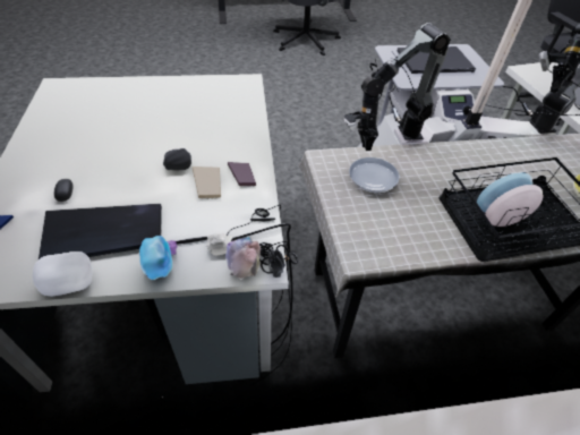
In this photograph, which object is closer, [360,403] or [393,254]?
[393,254]

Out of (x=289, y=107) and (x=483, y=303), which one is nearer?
(x=483, y=303)

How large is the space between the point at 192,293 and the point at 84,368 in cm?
90.5

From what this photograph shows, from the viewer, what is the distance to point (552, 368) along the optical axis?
185.4cm

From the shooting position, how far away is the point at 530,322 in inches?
78.99

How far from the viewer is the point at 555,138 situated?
1.769 meters

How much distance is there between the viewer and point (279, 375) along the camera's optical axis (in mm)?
1786

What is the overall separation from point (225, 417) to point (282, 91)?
243.3 centimetres

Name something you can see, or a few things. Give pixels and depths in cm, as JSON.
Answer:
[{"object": "grey plate", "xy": [359, 170], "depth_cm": 157.8}, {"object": "beige rectangular slab", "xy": [207, 186], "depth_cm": 146.9}, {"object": "pink plate", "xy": [513, 197], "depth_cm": 127.2}]

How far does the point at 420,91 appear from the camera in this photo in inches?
62.04

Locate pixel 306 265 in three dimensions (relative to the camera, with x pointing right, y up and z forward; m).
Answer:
(0.085, -0.249, 2.179)

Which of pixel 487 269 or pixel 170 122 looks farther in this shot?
pixel 170 122

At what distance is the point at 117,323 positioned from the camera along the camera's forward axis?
1919mm

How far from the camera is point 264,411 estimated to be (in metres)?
1.685

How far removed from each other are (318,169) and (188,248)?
57.6 cm

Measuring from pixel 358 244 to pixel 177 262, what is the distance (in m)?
0.565

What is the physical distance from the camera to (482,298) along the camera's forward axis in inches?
82.12

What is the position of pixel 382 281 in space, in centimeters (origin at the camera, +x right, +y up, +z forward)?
(28.7, -19.9, 130.6)
